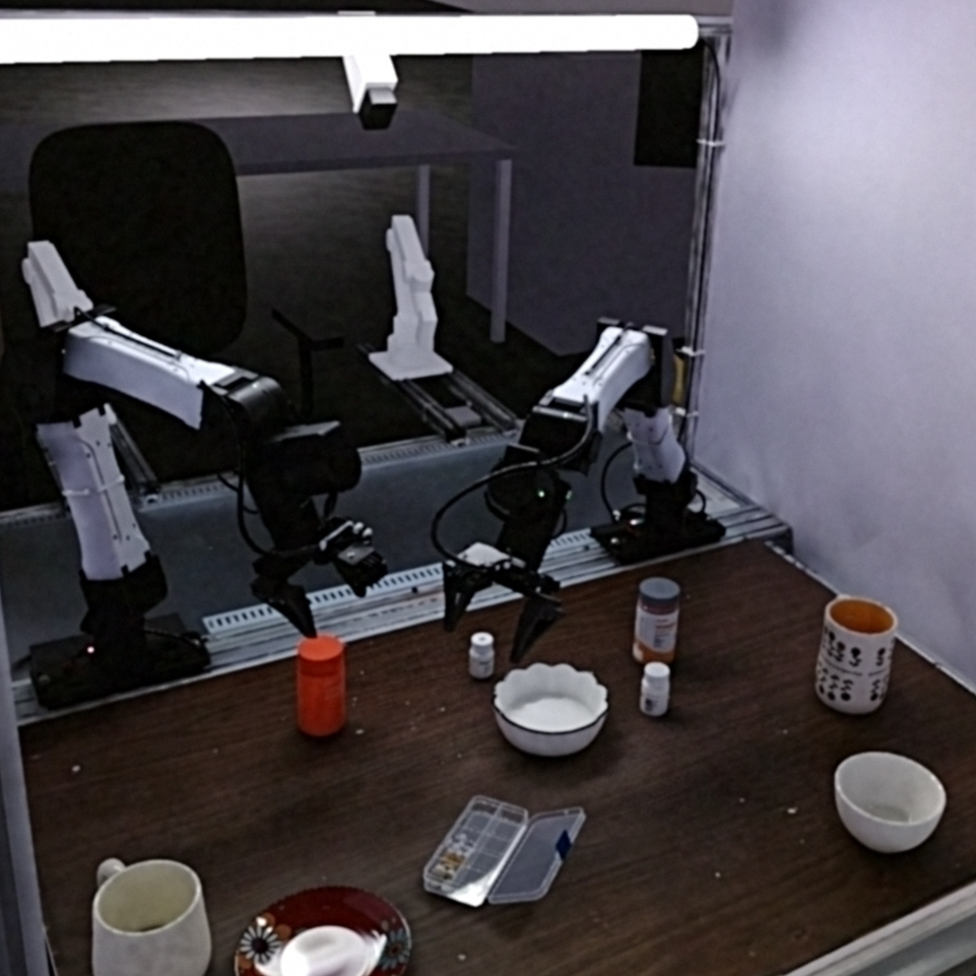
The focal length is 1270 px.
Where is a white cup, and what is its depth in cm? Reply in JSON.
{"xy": [134, 947], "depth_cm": 108.2}
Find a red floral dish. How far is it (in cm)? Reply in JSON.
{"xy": [345, 958], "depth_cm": 116.9}
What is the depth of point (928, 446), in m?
1.753
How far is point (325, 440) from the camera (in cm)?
129.5
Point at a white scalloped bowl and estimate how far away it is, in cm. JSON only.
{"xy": [551, 723], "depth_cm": 151.2}
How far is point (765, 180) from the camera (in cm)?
196.8
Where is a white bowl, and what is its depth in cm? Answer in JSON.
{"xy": [910, 796], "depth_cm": 140.1}
